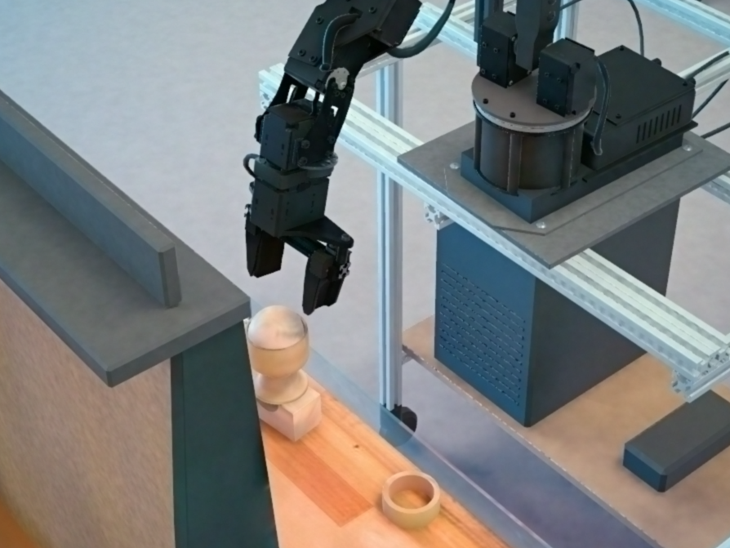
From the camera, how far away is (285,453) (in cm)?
106.1

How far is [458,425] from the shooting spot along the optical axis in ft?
6.041

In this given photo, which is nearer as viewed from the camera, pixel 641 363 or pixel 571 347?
pixel 571 347

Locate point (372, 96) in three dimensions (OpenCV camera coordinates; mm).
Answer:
(13, -305, 2466)

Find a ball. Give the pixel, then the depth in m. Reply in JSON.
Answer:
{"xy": [264, 330], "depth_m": 1.024}

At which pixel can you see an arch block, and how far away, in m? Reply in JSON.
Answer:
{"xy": [295, 414], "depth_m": 1.054}

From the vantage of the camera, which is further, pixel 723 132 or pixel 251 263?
pixel 723 132

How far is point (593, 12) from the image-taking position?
268.8cm

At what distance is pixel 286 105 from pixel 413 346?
0.784m

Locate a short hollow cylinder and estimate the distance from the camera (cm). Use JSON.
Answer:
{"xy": [404, 483], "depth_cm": 102.5}

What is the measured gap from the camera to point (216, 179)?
2.280 metres

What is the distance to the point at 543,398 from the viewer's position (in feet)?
5.169

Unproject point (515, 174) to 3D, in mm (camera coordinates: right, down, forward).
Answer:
(120, -79, 1141)

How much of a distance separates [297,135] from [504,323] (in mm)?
643

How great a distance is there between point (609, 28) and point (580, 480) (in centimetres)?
131.6

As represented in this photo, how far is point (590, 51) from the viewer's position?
3.588 ft

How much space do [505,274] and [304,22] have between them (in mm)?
1294

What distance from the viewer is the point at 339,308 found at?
202.7 cm

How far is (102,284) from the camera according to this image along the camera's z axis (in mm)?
639

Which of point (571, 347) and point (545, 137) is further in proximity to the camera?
point (571, 347)
